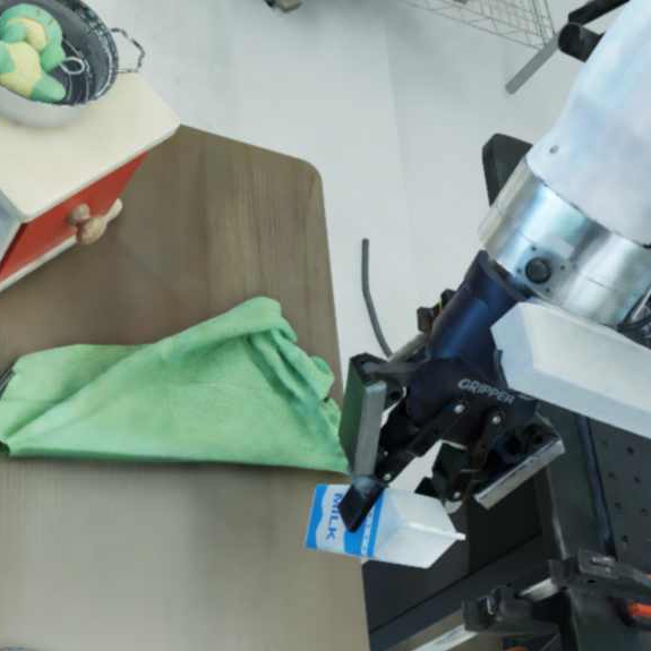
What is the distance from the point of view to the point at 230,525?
0.781 metres

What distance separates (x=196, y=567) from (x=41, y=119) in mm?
292

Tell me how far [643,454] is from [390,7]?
66.43 inches

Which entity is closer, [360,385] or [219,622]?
[360,385]

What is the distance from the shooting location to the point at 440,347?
628 mm

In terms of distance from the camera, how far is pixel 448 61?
2451 millimetres

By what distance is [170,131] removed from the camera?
0.777m

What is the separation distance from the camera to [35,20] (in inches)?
28.09

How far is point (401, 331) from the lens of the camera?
1.993 meters

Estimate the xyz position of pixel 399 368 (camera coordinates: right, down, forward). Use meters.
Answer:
(0.039, 0.023, 0.636)

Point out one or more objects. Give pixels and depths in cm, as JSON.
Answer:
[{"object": "green plush toy", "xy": [35, 48], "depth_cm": 71.4}, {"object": "green cloth", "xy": [253, 383], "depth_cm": 82.5}]

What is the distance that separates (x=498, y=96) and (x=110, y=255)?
1767 mm

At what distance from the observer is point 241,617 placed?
752mm

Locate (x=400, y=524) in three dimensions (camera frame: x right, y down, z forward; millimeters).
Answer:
(40, 107, 646)

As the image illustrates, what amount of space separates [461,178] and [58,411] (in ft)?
5.372

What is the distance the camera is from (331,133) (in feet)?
7.055

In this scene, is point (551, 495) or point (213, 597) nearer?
point (213, 597)

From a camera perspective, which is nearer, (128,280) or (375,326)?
(128,280)
